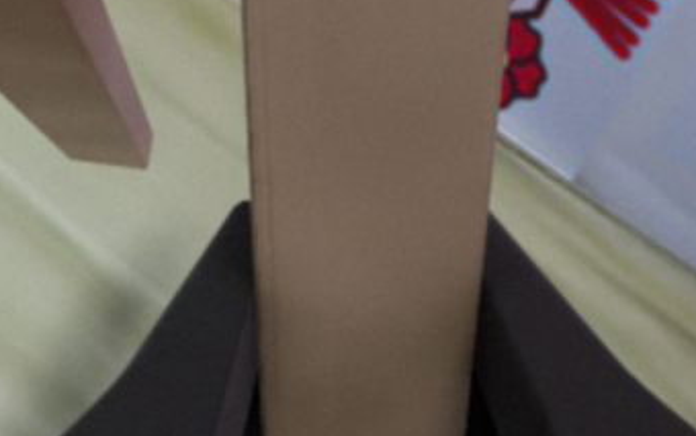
pixel (27, 3) farther than pixel (482, 125) by = 5 cm
farther from viewpoint pixel (410, 86) vs pixel (107, 121) = Pixel (107, 121)
true distance pixel (107, 121) to pixel (482, 125) = 14 cm
est. distance pixel (27, 3) to pixel (410, 86) = 7 cm
Euclidean distance pixel (576, 328) to pixel (435, 283) = 1 cm
lens-to-pixel (310, 136) distance = 7 cm
